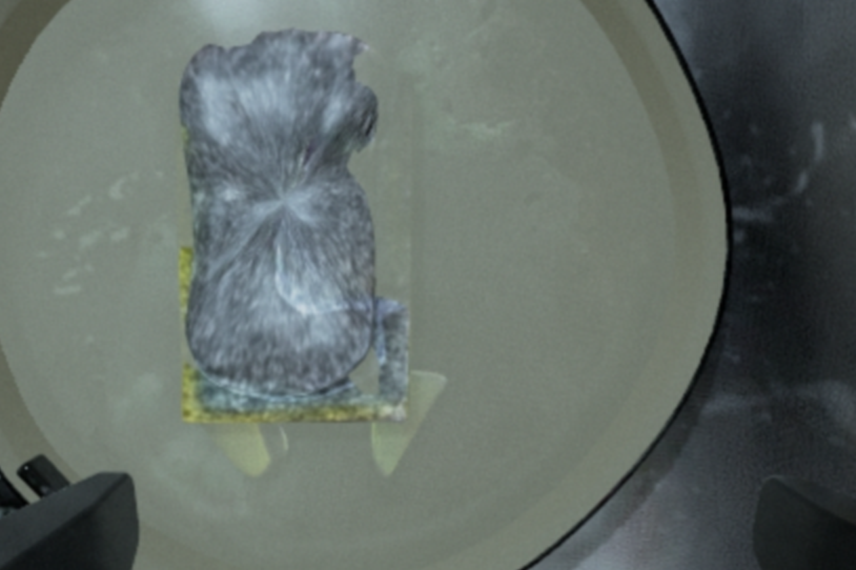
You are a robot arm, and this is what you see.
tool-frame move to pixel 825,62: Right by 3.6 inches, then up by 2.1 inches, then forward by 4.5 inches
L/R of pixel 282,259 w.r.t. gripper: Left
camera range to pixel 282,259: 10.0 inches
